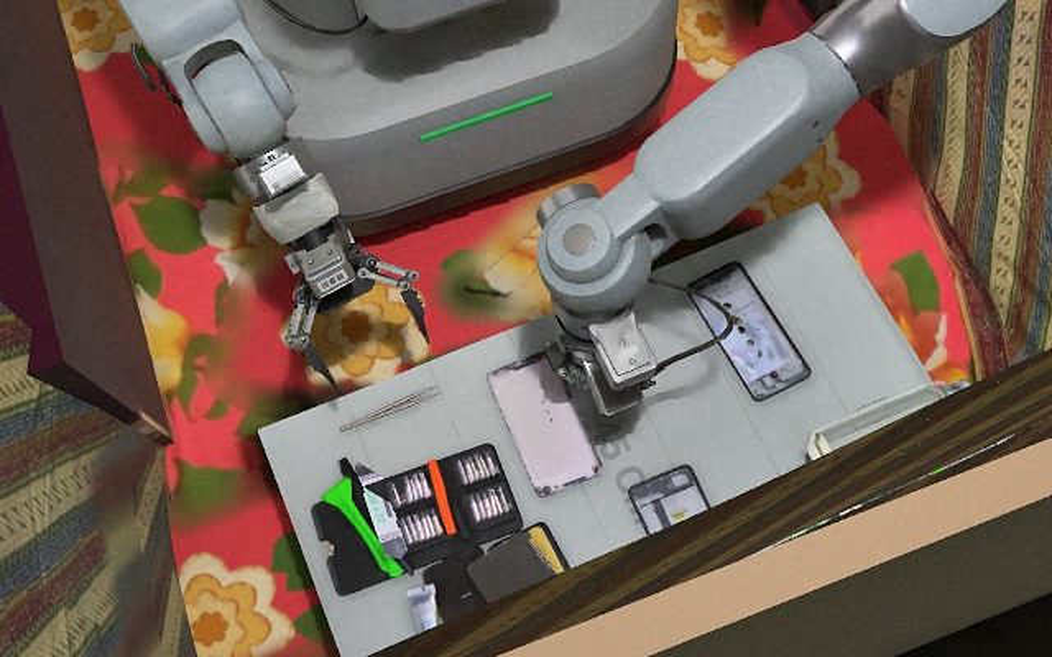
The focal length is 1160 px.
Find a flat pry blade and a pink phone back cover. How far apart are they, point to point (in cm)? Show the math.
Flat pry blade: pixel (388, 528), depth ≈ 120.7 cm
Pink phone back cover: pixel (551, 465), depth ≈ 123.3 cm
Gap in the image plane ≈ 18.0 cm
Depth gap = 123.3 - 120.7 = 2.6 cm
Distance = √(gap in the image plane² + depth gap²) = √(18.0² + 2.6²) = 18.2 cm
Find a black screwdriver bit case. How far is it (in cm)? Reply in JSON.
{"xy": [485, 513], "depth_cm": 120.9}
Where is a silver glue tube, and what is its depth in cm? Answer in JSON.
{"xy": [421, 620], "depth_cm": 116.2}
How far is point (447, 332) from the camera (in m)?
1.484
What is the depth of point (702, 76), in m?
1.600
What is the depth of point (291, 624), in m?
1.369
